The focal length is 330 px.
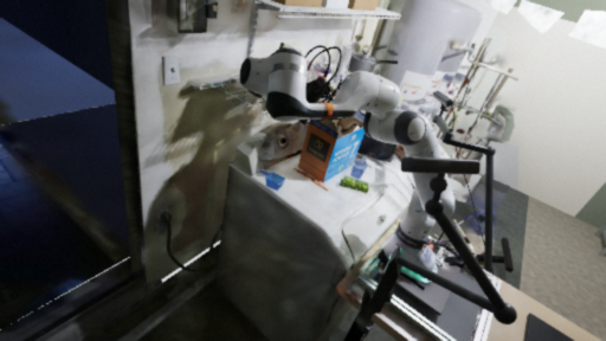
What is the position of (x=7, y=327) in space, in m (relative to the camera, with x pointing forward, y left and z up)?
(1.502, 1.360, -0.722)

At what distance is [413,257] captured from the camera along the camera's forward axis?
125.2 centimetres

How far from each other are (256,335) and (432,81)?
2150 mm

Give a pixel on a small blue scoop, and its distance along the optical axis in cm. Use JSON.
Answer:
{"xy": [276, 179], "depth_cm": 143.1}

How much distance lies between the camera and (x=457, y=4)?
2278 millimetres

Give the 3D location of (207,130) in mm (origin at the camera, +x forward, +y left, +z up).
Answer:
(1596, 466, 194)

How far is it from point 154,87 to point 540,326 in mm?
1730

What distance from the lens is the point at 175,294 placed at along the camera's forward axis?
1.855m

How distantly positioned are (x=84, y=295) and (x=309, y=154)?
138.8 cm

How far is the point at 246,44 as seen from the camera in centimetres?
153.2

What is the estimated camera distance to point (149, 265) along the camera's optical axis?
172.7cm

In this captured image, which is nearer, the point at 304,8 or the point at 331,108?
the point at 331,108

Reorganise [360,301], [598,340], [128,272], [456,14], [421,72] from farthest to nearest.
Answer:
1. [421,72]
2. [456,14]
3. [128,272]
4. [598,340]
5. [360,301]

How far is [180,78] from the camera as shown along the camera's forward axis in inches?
51.92

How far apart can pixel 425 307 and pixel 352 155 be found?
2.490 feet

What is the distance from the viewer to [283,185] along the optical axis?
144.3 centimetres

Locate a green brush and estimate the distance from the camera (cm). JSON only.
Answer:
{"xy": [353, 181], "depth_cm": 153.1}

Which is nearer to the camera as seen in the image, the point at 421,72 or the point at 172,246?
the point at 172,246

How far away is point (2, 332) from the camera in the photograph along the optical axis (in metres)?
1.482
